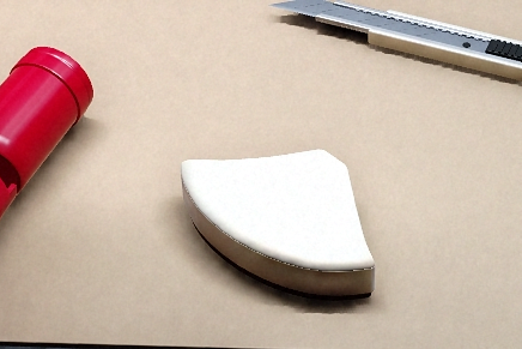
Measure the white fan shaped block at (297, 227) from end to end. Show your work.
Physical span ≈ 4.9 cm
Edges: (200, 235), (360, 222)
Span in the image = √((360 − 200)² + (235 − 222)²) = 161 px
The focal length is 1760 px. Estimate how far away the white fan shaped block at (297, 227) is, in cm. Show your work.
Depth = focal length × physical span ÷ span in the image = 1760 × 4.9 ÷ 161 = 53.6 cm
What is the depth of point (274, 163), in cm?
53.7
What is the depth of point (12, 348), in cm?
51.8
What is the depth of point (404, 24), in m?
0.589
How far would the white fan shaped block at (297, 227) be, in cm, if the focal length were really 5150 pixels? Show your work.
Depth = focal length × physical span ÷ span in the image = 5150 × 4.9 ÷ 161 = 156.7 cm
